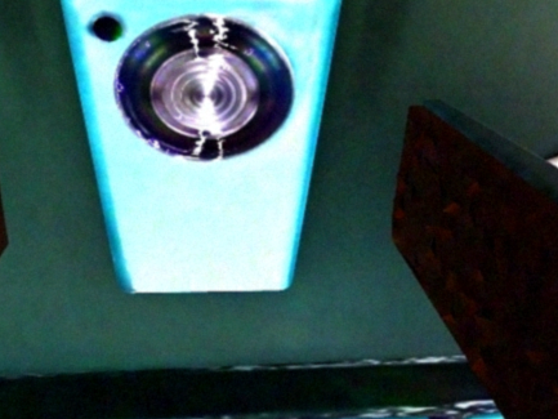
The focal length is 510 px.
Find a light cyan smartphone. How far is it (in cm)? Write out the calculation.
Pixel: (206, 175)
Edges: (86, 127), (318, 130)
Apparent size = sqrt((318 - 86)^2 + (130 - 127)^2) = 232 px
True size ≈ 5.4 cm
Distance from the camera = focal length * true size / apparent size = 510 * 5.4 / 232 = 11.9 cm
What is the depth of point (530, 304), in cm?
5.3
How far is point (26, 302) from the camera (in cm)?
17.5
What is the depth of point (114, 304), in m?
0.178
